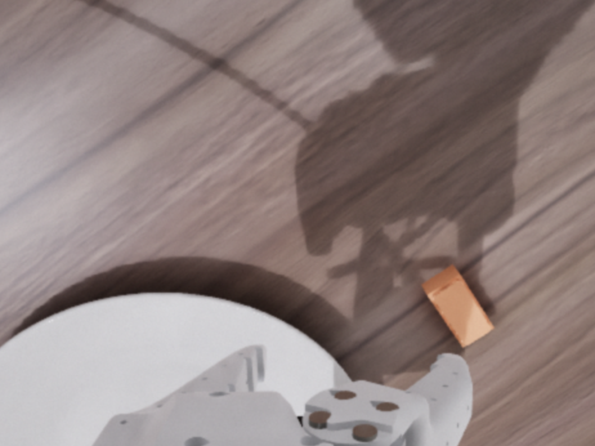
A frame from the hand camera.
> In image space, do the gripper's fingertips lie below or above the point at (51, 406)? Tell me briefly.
The gripper's fingertips appear above the point at (51, 406) in the picture.
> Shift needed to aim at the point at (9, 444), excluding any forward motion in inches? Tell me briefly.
Approximately 4.9 inches left and 2.1 inches down.
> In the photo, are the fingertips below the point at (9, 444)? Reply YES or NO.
NO.
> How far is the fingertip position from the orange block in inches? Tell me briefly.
3.1 inches away.
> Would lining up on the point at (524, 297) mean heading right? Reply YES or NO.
YES
